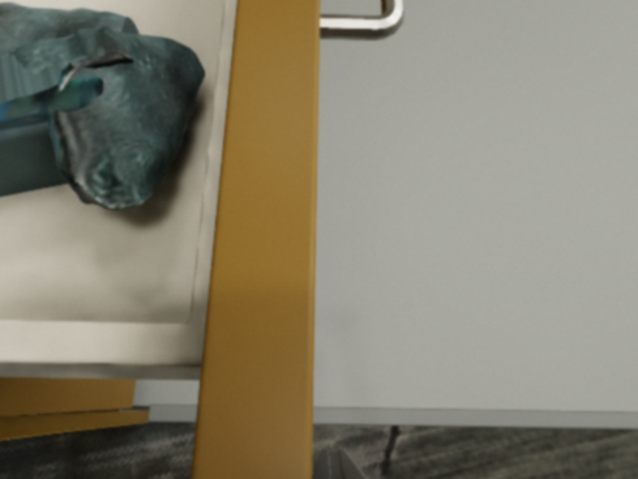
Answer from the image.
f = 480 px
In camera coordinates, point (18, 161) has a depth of 20 cm.
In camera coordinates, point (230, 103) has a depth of 10 cm.
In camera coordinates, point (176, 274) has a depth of 22 cm.
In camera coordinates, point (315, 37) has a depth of 10 cm.
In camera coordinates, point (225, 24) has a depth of 14 cm.
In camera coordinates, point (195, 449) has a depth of 8 cm.
